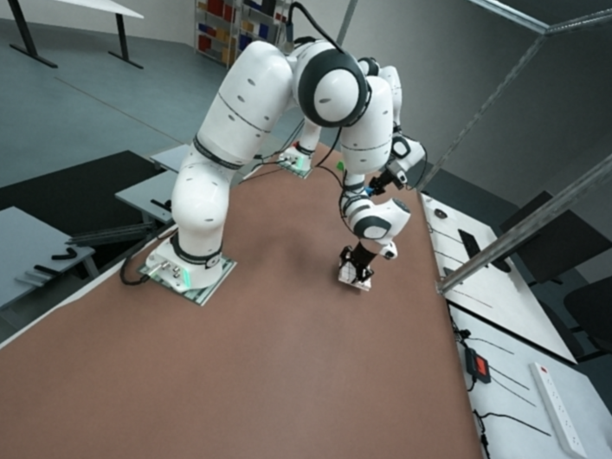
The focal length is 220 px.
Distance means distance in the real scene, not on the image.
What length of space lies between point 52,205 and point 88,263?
0.53 metres

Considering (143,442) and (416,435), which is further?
(416,435)

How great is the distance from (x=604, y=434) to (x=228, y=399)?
1423 millimetres

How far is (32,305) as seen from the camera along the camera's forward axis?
1075 mm

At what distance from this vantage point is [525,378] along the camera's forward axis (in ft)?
3.02

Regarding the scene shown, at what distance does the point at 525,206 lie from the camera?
1604 mm

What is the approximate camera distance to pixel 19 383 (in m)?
0.42

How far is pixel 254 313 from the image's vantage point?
27.37 inches

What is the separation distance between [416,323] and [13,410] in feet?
3.71

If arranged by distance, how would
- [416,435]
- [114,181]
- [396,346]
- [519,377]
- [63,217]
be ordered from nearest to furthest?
[416,435] < [396,346] < [519,377] < [63,217] < [114,181]

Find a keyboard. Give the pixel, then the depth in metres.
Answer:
(470, 240), 1.654 metres

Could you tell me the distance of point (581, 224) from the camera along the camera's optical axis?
4.007 feet

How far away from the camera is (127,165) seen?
5.787 feet

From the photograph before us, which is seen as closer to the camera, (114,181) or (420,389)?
(420,389)

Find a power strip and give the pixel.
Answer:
(545, 390)

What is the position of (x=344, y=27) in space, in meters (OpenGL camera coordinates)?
(0.260, 1.403, -1.556)

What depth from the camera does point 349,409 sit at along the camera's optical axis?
0.60 metres

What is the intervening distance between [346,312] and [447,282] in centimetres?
58.1

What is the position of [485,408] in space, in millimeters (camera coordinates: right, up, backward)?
(613, -615, -758)
